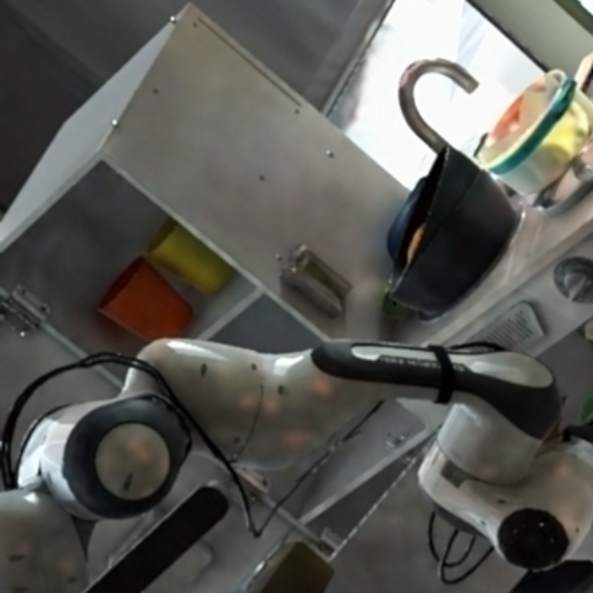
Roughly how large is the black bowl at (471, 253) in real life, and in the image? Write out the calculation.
Actual span: about 15.3 cm
Edge pixels: (418, 310), (504, 192)
Apparent span = sqrt((504 - 418)^2 + (310 - 192)^2) = 146 px
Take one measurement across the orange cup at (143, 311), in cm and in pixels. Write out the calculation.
Actual span: about 6.9 cm
Edge pixels: (127, 328), (171, 283)
Apparent span = sqrt((171 - 127)^2 + (328 - 283)^2) = 63 px
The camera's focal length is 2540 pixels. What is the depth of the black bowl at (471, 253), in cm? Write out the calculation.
Depth = focal length * actual span / apparent span = 2540 * 15.3 / 146 = 266.2 cm
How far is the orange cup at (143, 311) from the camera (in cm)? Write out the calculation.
Depth = focal length * actual span / apparent span = 2540 * 6.9 / 63 = 278.2 cm
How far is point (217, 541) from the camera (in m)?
2.887
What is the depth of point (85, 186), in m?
2.910
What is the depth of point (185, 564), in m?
2.856
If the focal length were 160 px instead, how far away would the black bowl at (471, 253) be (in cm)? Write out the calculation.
Depth = focal length * actual span / apparent span = 160 * 15.3 / 146 = 16.8 cm
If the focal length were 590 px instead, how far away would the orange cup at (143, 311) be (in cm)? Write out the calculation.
Depth = focal length * actual span / apparent span = 590 * 6.9 / 63 = 64.6 cm
